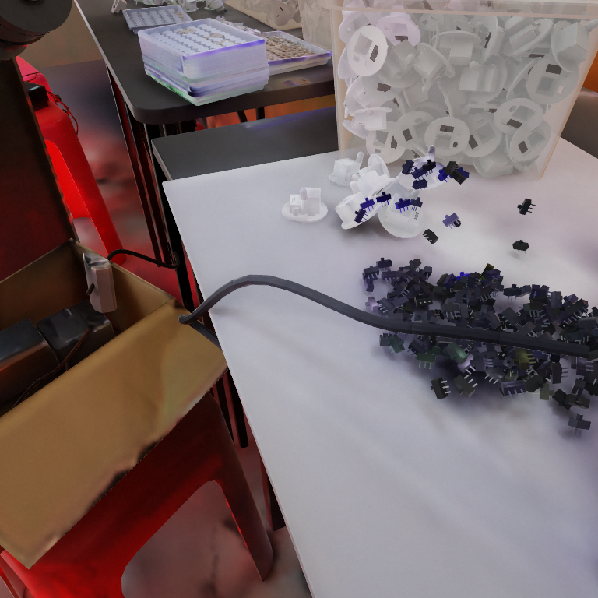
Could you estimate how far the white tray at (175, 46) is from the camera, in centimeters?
56.8 centimeters
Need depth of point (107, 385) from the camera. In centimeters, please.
49.3 centimeters
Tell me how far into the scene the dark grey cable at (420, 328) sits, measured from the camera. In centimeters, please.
22.5 centimeters
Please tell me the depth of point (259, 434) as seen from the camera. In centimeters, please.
23.6 centimeters
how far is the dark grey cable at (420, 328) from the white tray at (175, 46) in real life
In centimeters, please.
48.4 centimeters
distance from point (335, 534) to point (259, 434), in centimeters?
5.5 centimeters
